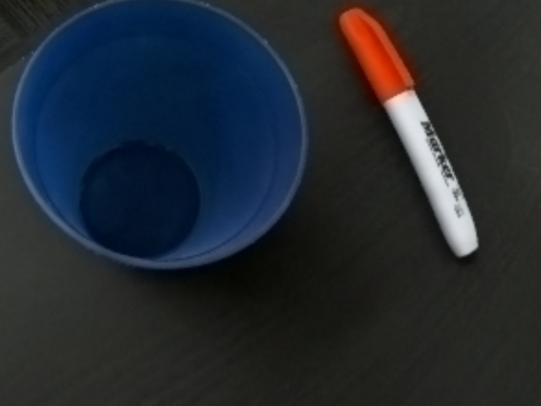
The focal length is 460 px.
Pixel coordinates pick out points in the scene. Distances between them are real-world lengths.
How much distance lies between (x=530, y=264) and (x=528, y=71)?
14.3cm

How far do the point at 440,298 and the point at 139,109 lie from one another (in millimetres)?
169

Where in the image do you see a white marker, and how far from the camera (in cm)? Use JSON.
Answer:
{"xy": [460, 240], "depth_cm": 22.1}

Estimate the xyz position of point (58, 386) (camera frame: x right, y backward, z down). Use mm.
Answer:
(-78, -154, 71)

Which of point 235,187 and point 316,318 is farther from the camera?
point 316,318

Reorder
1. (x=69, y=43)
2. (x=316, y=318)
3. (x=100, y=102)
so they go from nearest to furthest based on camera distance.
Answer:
(x=69, y=43) → (x=100, y=102) → (x=316, y=318)

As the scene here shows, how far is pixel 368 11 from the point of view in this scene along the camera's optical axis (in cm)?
25.6

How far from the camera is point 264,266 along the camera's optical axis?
0.195 m

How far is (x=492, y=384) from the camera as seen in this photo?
0.740 ft

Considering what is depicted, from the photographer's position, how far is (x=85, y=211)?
0.171 m

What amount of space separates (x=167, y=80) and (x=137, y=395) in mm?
119

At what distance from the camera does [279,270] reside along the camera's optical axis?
0.197 meters

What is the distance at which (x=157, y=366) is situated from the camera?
6.67 inches

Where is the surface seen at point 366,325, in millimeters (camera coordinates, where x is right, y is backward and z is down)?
(45, -205, 54)

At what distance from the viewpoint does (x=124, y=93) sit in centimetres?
15.3

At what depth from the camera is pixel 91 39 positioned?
0.119 meters

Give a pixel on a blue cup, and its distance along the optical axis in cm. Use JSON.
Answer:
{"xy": [218, 128], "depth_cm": 16.2}

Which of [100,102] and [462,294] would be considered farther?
[462,294]

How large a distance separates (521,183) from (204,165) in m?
0.205
